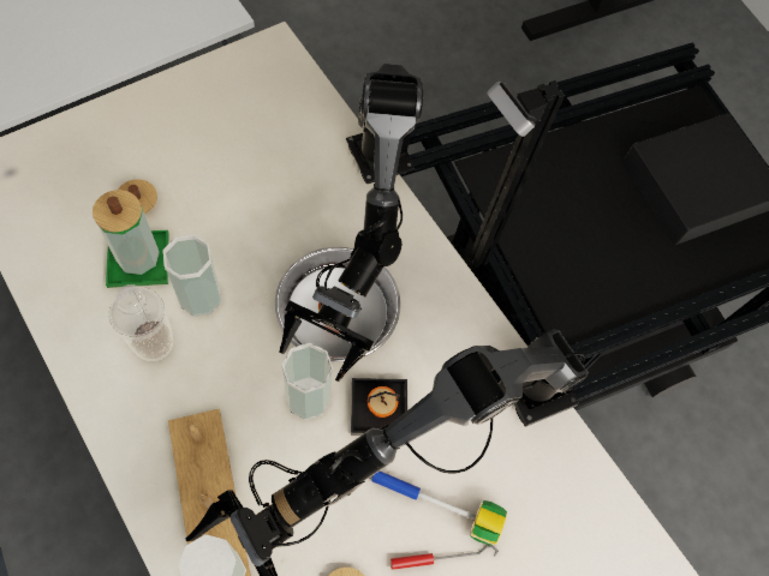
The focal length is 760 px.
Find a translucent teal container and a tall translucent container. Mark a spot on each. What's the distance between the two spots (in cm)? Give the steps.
Translucent teal container: at (316, 364), depth ≈ 134.2 cm
Tall translucent container: at (129, 245), depth ≈ 137.4 cm
Difference in the image plane ≈ 40.2 cm
Depth difference = 137.4 − 134.2 = 3.2 cm
Distance = √(difference in the image plane² + depth difference²) = √(40.2² + 3.2²) = 40.3 cm
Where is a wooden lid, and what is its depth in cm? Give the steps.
Pixel: (114, 215)
Edge pixels: (92, 210), (141, 210)
Size in pixels = 141 − 92 = 49 px
Actual size ≈ 8.3 cm
Distance = focal length × actual size / size in pixels = 760 × 8.3 / 49 = 128.7 cm
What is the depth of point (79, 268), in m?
1.488
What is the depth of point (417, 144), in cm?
259.7
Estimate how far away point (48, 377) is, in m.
2.149
